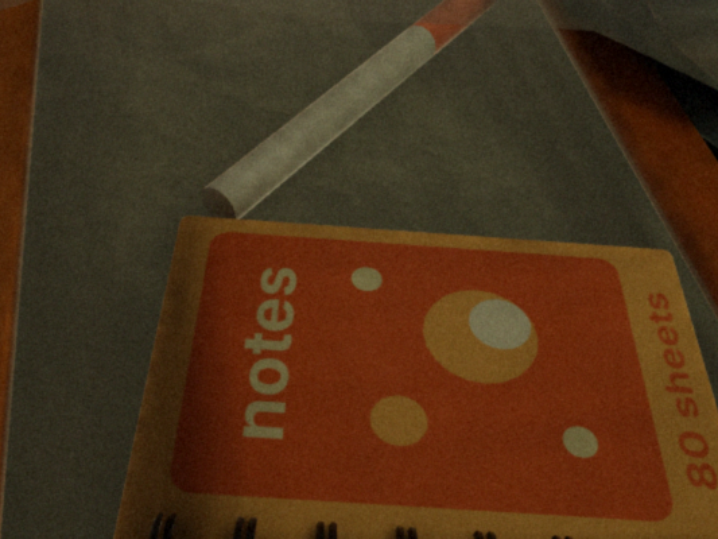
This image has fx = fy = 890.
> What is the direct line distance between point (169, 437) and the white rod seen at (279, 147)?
The distance of point (169, 437) from the white rod seen at (279, 147) is about 0.076 m.
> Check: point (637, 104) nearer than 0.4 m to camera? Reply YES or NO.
YES
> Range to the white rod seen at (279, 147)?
In camera coordinates, the white rod seen at (279, 147) has a depth of 0.201 m.
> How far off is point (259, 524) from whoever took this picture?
Along the camera's viewing axis, point (259, 524) is 0.141 m out.
